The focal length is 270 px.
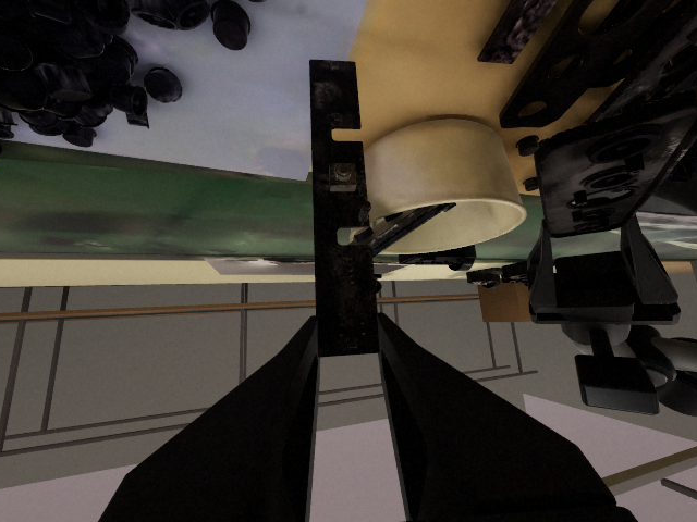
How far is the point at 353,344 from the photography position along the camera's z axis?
0.105 meters

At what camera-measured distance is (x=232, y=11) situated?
5.67 inches

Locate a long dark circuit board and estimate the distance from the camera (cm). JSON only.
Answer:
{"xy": [347, 270], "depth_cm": 11.4}

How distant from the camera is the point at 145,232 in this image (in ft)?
1.576

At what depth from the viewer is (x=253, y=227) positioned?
48.9cm

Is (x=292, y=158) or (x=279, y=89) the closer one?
(x=279, y=89)

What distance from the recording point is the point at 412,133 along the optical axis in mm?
234

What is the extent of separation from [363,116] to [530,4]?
0.406ft

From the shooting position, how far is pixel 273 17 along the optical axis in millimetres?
153

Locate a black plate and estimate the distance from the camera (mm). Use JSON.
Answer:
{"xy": [555, 174], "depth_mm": 132}

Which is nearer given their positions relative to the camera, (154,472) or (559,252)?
(154,472)

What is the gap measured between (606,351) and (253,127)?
0.365 meters

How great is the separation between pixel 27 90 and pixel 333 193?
17.0 cm

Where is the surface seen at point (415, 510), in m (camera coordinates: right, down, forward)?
(0.018, 0.068, 0.074)

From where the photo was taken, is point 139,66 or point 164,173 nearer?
point 139,66

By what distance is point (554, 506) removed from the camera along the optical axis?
36 millimetres

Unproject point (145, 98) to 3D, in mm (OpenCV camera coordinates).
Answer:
(-136, -110, 183)

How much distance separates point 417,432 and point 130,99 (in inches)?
9.30

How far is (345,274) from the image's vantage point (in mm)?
114
